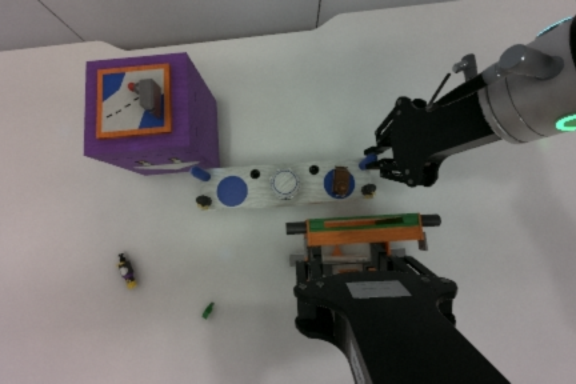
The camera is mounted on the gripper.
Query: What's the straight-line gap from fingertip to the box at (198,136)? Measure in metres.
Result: ~0.214 meters
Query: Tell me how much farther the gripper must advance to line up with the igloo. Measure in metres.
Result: ~0.090 meters
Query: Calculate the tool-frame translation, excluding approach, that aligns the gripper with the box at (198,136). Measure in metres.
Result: Left: 0.157 meters; up: 0.109 meters
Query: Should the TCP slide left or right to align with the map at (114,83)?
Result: Left
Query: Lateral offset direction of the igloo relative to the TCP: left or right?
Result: Left
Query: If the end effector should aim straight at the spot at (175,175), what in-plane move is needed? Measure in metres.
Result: Left: 0.223 meters; up: 0.058 meters
